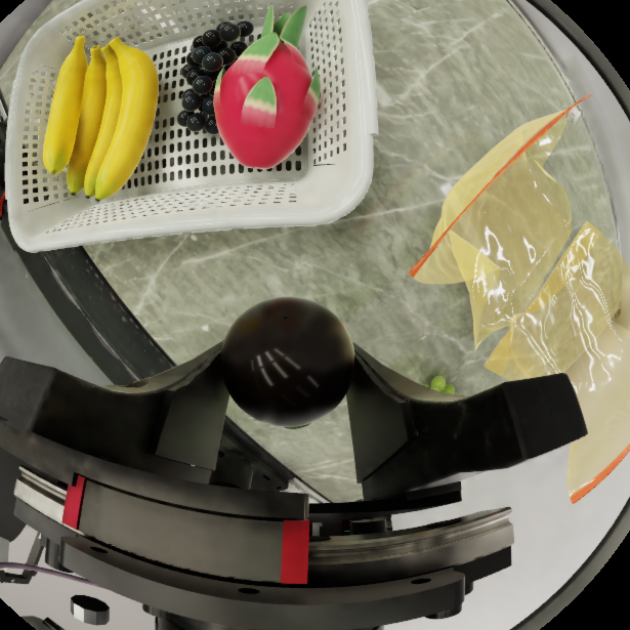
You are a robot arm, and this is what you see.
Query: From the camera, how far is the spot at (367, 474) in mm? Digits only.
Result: 96
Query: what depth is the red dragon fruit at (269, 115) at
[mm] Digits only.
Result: 163
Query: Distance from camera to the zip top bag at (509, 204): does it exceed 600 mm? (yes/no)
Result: No
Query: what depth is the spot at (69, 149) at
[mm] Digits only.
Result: 163
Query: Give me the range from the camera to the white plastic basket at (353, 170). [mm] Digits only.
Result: 165
